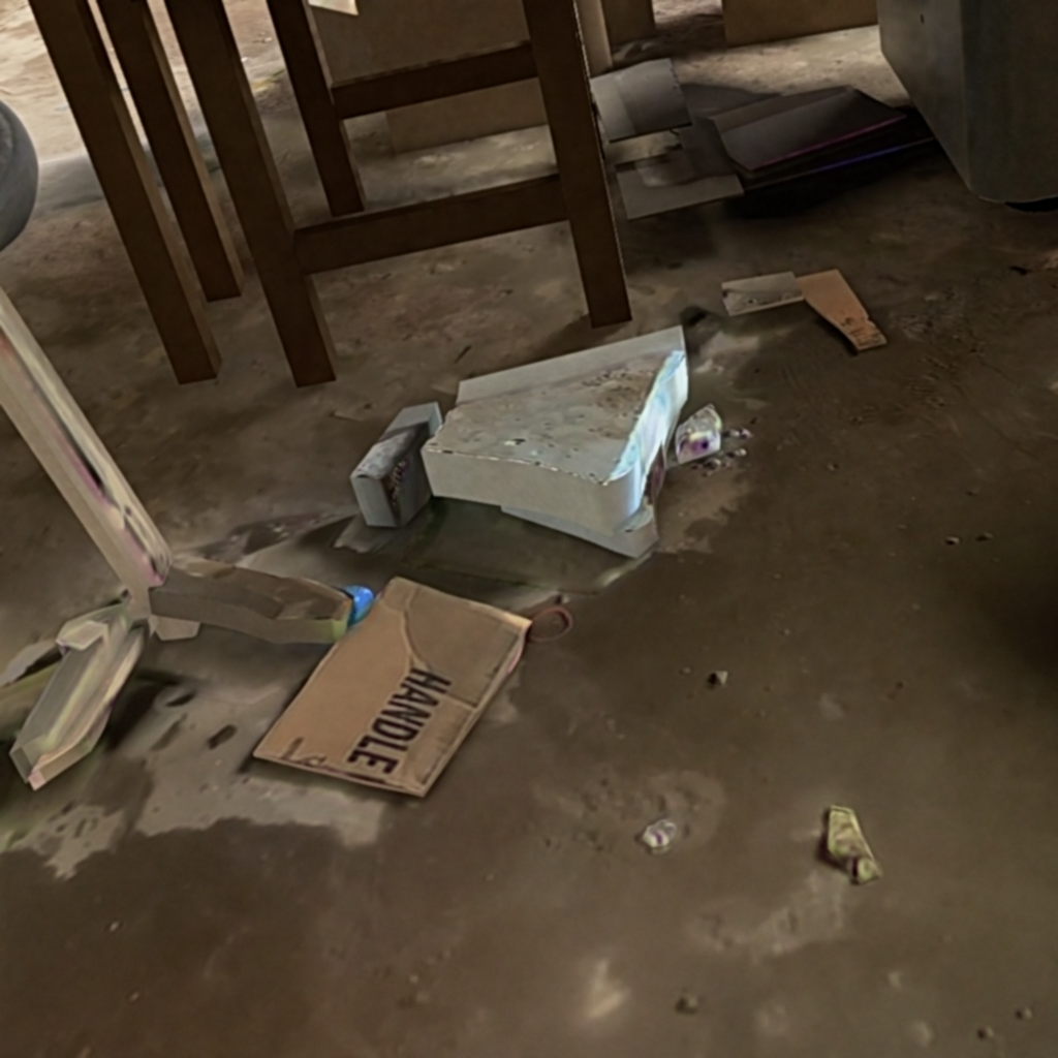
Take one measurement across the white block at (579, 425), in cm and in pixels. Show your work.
True size ≈ 17.6 cm
Endpoints: (456, 401), (668, 443)
Apparent size = sqrt((668 - 456)^2 + (443 - 401)^2) = 216 px
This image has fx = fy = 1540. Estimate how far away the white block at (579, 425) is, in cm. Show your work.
Depth = focal length * true size / apparent size = 1540 * 17.6 / 216 = 125.5 cm
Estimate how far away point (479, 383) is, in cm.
128.3
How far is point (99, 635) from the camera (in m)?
1.115
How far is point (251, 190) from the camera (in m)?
1.390
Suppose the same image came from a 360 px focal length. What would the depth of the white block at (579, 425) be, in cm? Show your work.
Depth = focal length * true size / apparent size = 360 * 17.6 / 216 = 29.3 cm
